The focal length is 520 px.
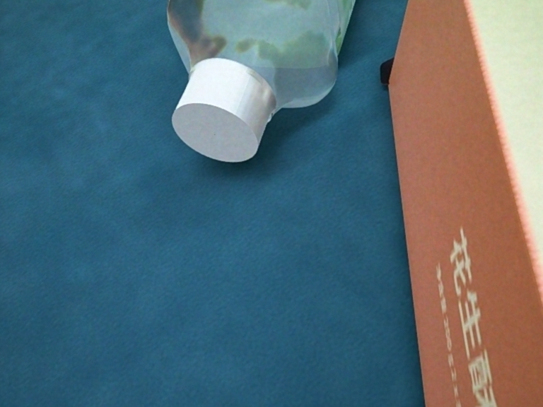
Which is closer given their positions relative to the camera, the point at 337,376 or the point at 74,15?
the point at 337,376

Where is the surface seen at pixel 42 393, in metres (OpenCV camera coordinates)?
(-0.073, 0.061, 0.166)

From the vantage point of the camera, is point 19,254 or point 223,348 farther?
point 19,254

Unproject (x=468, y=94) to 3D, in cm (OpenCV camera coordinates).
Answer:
(4.2, -2.3, 11.0)

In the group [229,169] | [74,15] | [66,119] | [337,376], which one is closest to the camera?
[337,376]

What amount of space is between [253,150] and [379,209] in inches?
1.85

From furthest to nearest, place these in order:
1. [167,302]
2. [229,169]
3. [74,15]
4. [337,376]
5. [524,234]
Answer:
[74,15], [229,169], [167,302], [337,376], [524,234]

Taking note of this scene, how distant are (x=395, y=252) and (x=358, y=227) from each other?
1.5cm

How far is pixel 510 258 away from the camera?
0.087m

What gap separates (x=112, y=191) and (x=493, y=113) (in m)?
0.153

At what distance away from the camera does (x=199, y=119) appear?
169mm

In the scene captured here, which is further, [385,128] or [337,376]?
[385,128]

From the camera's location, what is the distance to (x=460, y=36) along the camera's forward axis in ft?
0.380

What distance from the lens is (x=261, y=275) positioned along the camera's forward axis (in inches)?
6.76

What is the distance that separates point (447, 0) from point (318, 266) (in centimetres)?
8.6

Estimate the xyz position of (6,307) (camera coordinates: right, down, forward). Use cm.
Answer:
(-9.5, 3.8, 18.7)

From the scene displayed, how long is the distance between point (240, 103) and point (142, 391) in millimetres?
94

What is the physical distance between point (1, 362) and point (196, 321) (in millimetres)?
69

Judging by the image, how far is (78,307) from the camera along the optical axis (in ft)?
0.593

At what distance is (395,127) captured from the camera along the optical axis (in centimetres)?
18.7

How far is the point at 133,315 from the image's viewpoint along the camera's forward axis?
17.4 cm

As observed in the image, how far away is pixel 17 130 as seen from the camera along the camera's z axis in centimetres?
24.1

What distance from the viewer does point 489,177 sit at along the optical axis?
9.7cm
